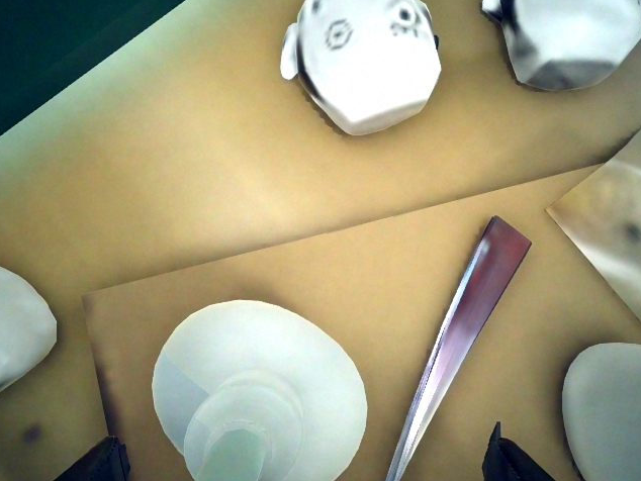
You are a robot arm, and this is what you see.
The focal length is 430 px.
The distance between the camera and the spot at x=429, y=463 comes out to 5.1 inches.
The distance from the camera to the tweezers seen at x=455, y=335 is 5.1 inches.
From the spot at x=509, y=313 to the white squeeze bottle seen at x=298, y=376 it is 3.6 inches.
Measured from the camera, the white squeeze bottle seen at x=298, y=376 is 2.9 inches away.
As for the spot at x=509, y=313 and the spot at x=301, y=403, the farther away is the spot at x=509, y=313.
As the crow flies, the spot at x=328, y=304 to the tweezers seen at x=455, y=335 is 1.6 inches.
